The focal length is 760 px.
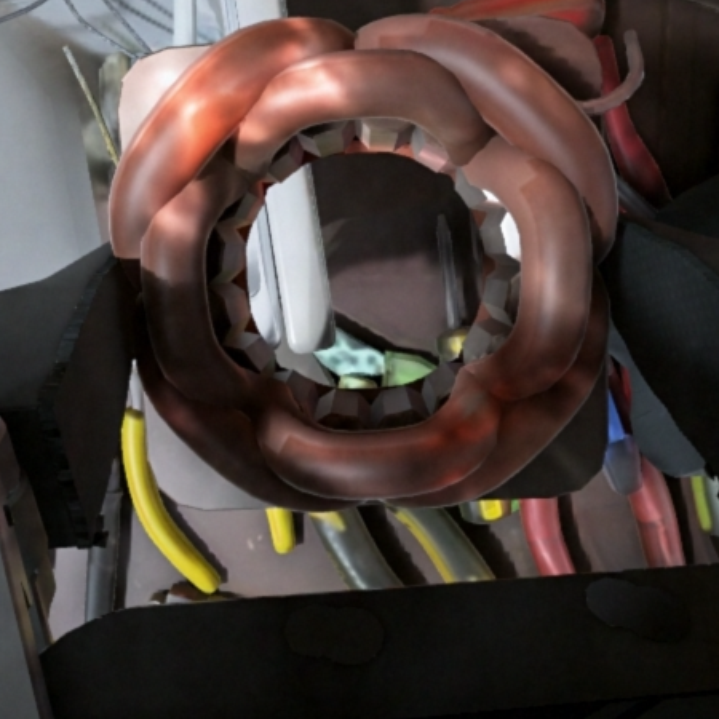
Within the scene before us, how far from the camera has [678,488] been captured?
0.31 metres

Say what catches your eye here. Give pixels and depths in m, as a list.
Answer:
- narrow white bar [187,13]: 0.229 m
- copper wound stator [537,433]: 0.110 m

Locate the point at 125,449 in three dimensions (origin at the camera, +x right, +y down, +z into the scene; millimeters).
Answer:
(-89, 34, 286)

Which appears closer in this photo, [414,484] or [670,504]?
[414,484]

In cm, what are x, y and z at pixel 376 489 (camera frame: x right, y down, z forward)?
(0.2, 1.8, 10.5)

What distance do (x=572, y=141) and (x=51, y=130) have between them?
0.23 meters

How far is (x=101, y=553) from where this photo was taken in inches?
11.29

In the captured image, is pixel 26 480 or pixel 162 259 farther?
pixel 162 259

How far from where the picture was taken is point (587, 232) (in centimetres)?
10.3

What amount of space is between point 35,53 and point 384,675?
268mm

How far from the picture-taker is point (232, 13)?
19.7 cm

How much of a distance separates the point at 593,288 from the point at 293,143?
5.1cm

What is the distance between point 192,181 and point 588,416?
0.231 feet

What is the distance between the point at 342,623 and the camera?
0.05 metres

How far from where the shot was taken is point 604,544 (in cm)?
30.9

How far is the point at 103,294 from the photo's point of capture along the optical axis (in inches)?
3.84

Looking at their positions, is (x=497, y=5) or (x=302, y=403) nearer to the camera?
(x=302, y=403)

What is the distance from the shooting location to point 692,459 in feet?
0.87
